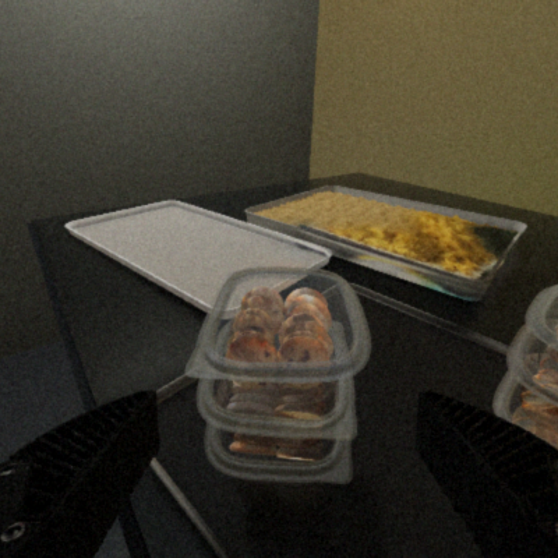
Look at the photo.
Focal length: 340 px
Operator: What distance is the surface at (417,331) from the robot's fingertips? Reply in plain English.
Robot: The surface at (417,331) is located 0.394 metres from the end effector's fingertips.
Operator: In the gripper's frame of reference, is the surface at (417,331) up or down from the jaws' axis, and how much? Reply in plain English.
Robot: For the arm to point straight at the surface at (417,331), its up/down shift in the gripper's own frame is 0.079 metres down.
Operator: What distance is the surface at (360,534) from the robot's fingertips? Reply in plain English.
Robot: The surface at (360,534) is located 0.189 metres from the end effector's fingertips.
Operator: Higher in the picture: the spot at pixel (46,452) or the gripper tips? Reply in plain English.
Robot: In the picture, the gripper tips appear higher than the spot at pixel (46,452).
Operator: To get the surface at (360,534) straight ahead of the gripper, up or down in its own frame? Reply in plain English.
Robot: In the tool frame, pointing straight at the surface at (360,534) requires the gripper to move down.
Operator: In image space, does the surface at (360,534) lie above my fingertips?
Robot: No.
